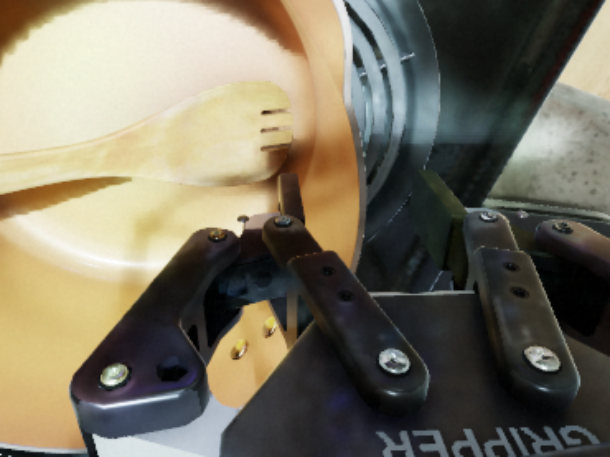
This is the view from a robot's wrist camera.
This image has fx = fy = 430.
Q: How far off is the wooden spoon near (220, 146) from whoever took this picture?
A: approximately 0.229 m
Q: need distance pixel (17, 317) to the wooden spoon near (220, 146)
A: approximately 0.145 m
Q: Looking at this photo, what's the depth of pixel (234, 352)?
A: approximately 0.208 m
